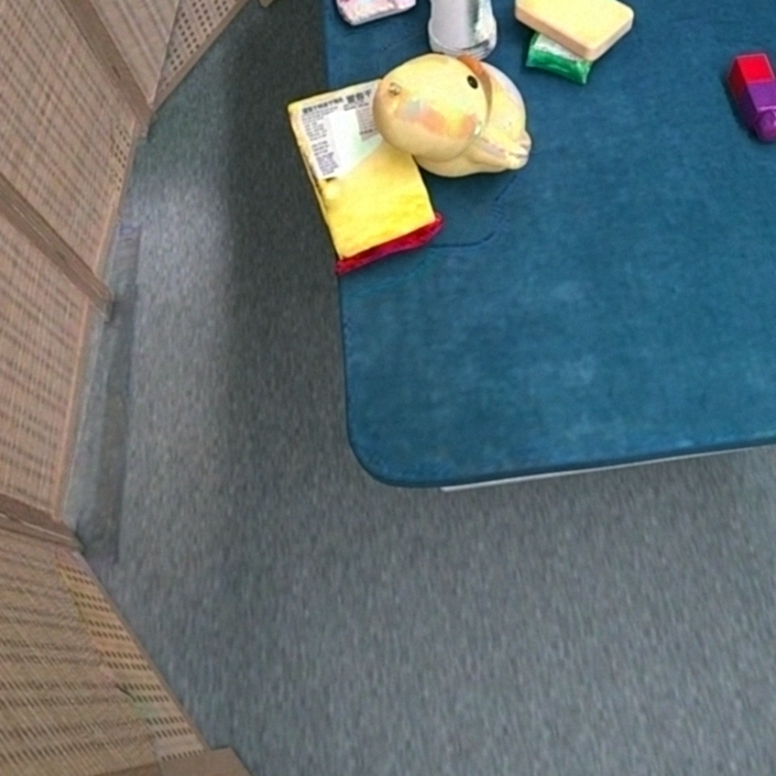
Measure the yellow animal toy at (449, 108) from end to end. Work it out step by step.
True span ≈ 11.4 cm
Edges: (443, 53), (457, 175)
Span in pixels = √((457 − 443)² + (175 − 53)²) = 123 px
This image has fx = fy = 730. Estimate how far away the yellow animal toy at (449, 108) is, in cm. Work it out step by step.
Depth = focal length × true span ÷ span in pixels = 730 × 11.4 ÷ 123 = 67.7 cm
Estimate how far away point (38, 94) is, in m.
1.327
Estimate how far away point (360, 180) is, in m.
0.696
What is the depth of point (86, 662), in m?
1.000
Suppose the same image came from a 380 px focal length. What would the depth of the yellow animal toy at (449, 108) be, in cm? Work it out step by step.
Depth = focal length × true span ÷ span in pixels = 380 × 11.4 ÷ 123 = 35.2 cm
